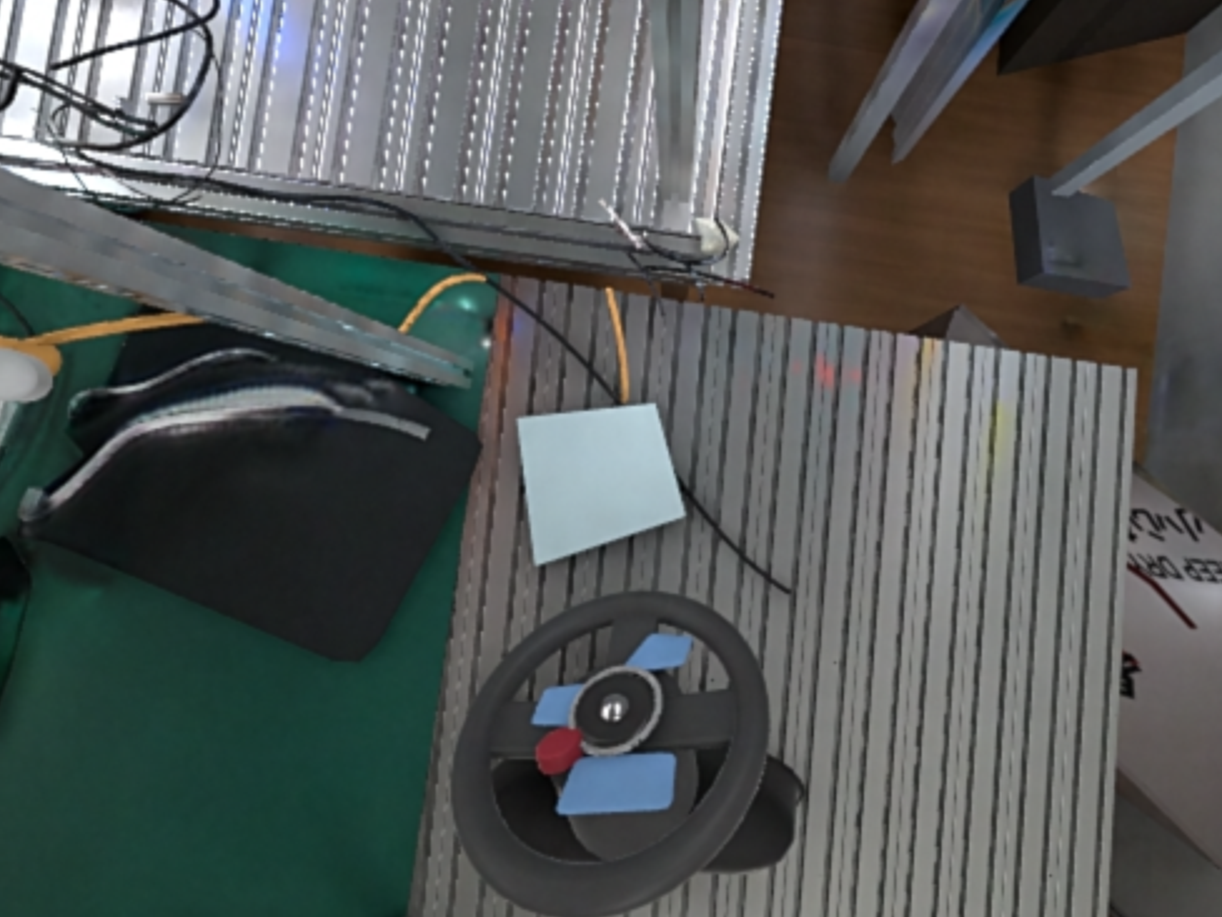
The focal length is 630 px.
The distance separating the steering wheel at <607, 833> and the pale blue panel at <582, 469> is roughly 31.9 cm.
The real-world width of the steering wheel is close to 24.1 cm.
Width-wise, the pale blue panel comes in at 15.0 cm.
Measured from the camera, the steering wheel is 48.8 cm away.
